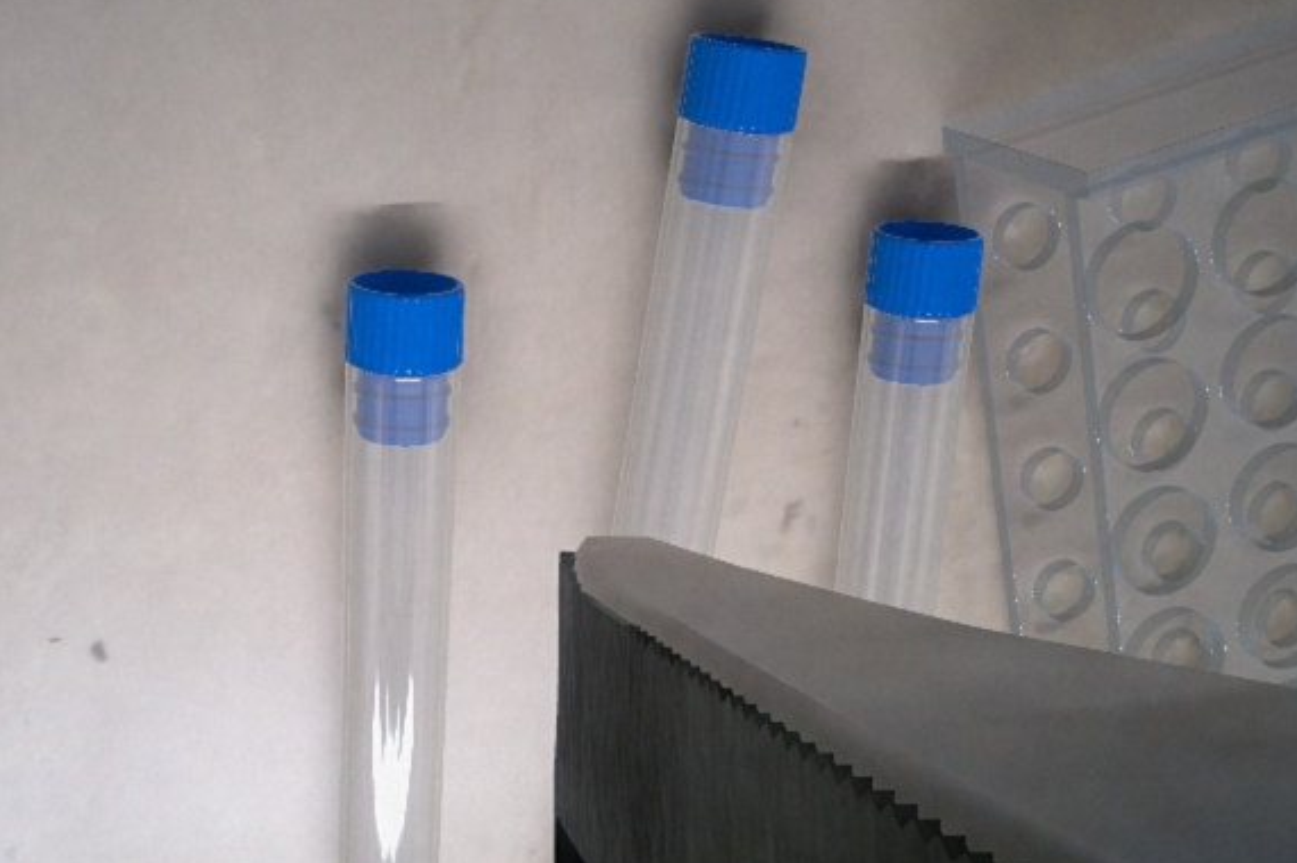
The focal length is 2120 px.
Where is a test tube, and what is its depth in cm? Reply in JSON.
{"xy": [927, 403], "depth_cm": 29.4}
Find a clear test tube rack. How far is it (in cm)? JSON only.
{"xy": [1186, 221], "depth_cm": 27.3}
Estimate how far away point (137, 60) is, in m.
0.260
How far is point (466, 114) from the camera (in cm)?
27.5
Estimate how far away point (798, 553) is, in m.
0.314
